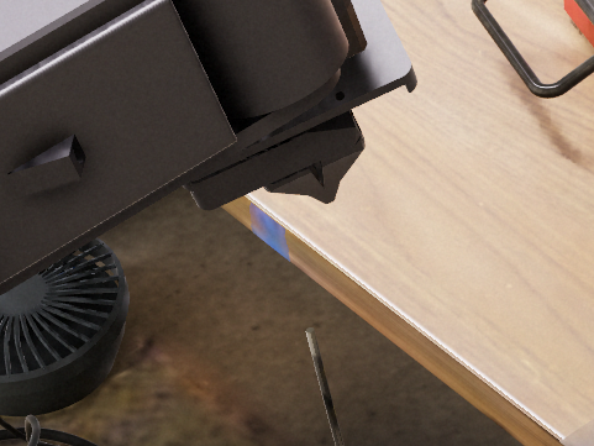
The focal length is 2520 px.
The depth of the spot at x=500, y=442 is 8 ft.
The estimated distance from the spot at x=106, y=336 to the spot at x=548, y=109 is 4 ft.
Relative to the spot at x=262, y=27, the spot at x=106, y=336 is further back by 5 ft.
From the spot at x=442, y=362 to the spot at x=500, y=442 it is 4 ft.
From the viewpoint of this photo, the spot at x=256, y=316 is 8 ft away.
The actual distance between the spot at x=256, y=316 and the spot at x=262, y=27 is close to 6 ft.
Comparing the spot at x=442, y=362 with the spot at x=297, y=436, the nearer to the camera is the spot at x=442, y=362.
